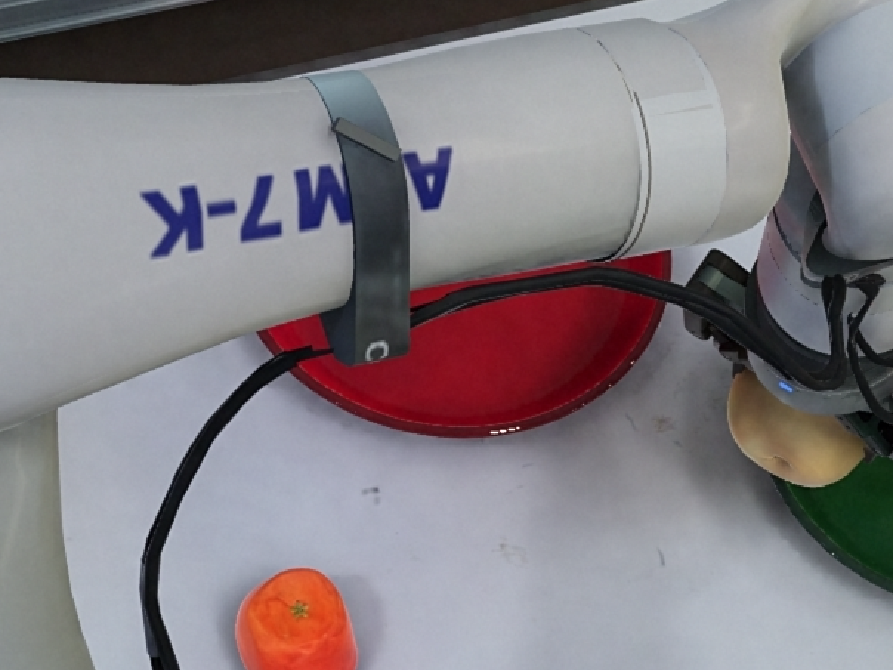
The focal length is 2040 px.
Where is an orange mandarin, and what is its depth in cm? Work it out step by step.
Pixel: (284, 647)
Edge pixels: (245, 665), (348, 614)
Span in the image = sqrt((348 - 245)^2 + (665 - 614)^2) = 115 px
Actual span: about 5.6 cm
Distance from the camera = focal length * actual span / span in the image = 2040 * 5.6 / 115 = 99.3 cm
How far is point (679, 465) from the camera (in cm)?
111.8
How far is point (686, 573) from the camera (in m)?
1.08
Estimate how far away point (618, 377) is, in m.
1.10
